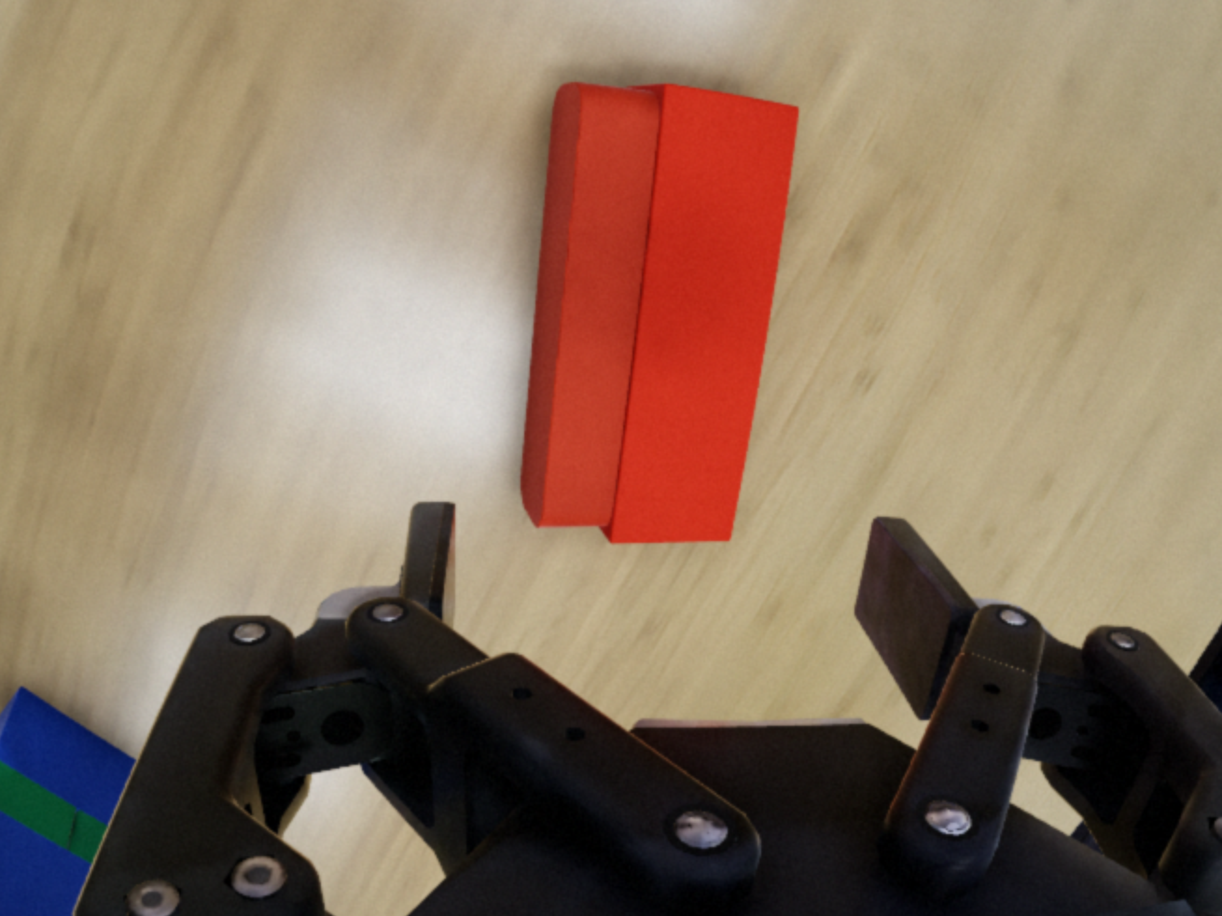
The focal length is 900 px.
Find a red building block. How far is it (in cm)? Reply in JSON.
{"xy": [612, 351], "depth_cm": 22.9}
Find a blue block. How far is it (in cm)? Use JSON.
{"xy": [101, 767], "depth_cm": 27.3}
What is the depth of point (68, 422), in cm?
23.3
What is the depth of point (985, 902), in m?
0.08
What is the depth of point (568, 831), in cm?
8.6
